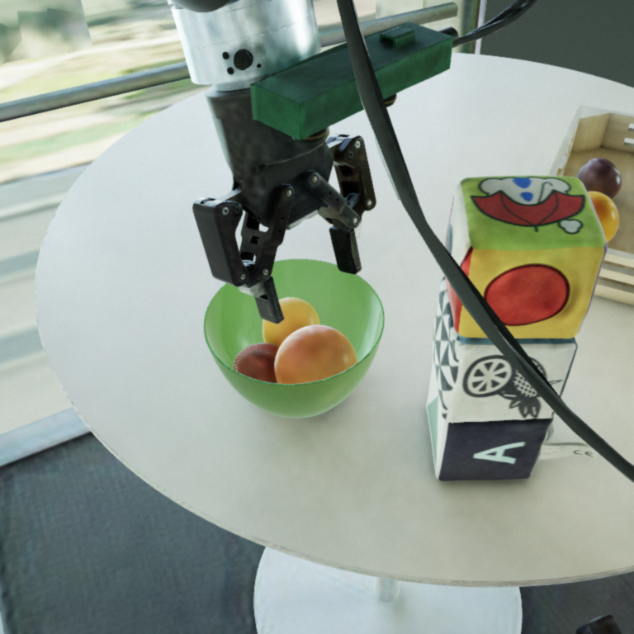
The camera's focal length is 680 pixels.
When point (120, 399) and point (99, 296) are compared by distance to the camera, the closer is point (120, 399).
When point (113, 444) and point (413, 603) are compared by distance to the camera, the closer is point (113, 444).
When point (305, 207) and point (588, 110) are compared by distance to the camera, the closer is point (305, 207).
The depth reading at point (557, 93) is 102 cm.
